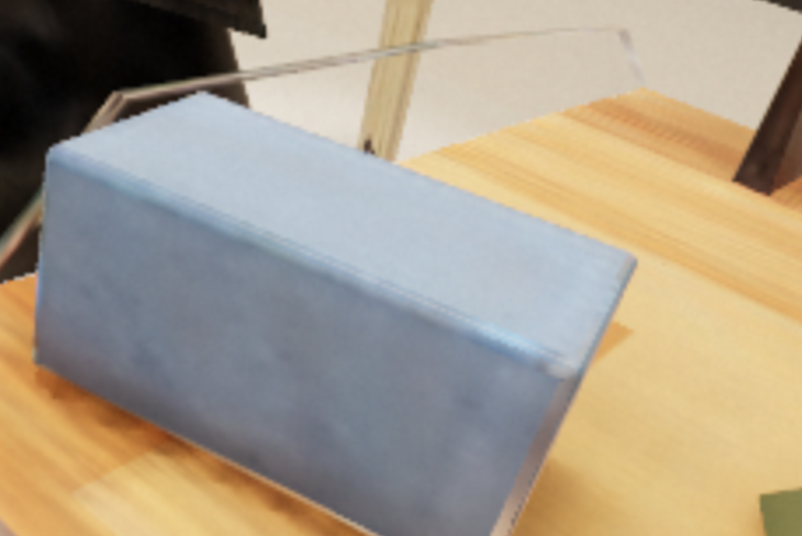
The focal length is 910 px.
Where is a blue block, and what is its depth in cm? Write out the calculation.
Location: (323, 260)
Endpoints: (45, 186), (563, 425)
Size in the image = √((563 - 45)² + (425 - 186)²) = 570 px
Actual size ≈ 5.8 cm
Distance = focal length · actual size / size in the image = 910 · 5.8 / 570 = 9.3 cm
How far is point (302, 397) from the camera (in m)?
0.091
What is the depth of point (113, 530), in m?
0.090
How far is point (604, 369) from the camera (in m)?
0.135
